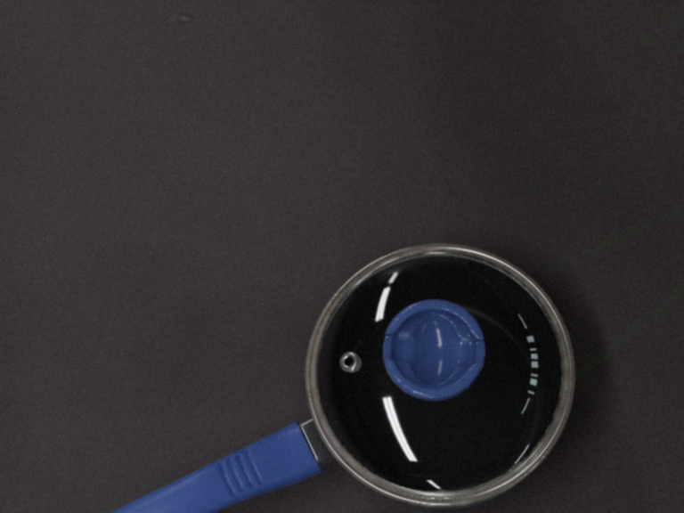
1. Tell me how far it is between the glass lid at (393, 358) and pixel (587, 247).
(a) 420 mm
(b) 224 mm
b
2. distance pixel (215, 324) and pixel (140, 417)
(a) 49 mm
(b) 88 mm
b
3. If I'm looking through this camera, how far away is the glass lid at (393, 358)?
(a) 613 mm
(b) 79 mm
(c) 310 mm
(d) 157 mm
a
